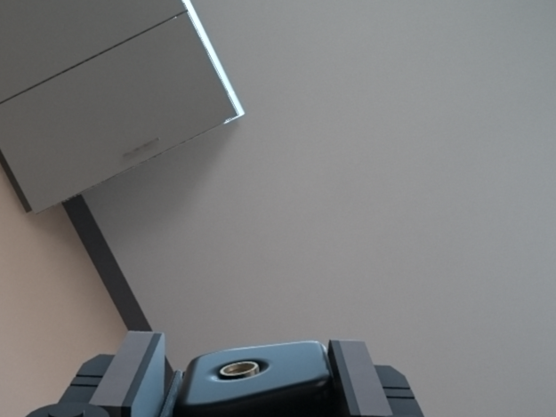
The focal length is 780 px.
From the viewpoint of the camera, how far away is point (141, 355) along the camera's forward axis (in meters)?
0.140

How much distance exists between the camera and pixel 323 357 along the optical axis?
0.498 feet

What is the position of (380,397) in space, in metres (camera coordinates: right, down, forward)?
(0.017, 0.031, 0.127)

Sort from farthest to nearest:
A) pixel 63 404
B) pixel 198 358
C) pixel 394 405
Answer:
pixel 198 358, pixel 394 405, pixel 63 404

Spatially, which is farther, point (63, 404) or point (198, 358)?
point (198, 358)

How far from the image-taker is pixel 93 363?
145 millimetres

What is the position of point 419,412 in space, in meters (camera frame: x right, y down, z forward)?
(0.024, 0.034, 0.131)

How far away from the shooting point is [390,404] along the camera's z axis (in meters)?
0.134

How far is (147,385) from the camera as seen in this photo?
135mm

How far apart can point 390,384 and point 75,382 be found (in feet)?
0.184

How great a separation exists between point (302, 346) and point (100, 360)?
4.1 cm

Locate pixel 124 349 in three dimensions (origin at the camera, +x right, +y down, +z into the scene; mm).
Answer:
(-28, 26, 142)

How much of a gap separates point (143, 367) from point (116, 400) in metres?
0.014

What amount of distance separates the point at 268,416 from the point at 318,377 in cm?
1.2

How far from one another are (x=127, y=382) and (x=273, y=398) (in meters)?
0.026

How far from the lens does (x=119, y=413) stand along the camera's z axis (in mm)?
119

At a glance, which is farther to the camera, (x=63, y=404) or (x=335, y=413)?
(x=335, y=413)

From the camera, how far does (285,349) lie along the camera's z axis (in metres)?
0.160

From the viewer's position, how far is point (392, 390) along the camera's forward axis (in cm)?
14.0

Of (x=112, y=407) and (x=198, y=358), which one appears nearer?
(x=112, y=407)

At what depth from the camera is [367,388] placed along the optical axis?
5.11 inches

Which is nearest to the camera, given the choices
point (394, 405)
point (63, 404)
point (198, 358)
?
point (63, 404)
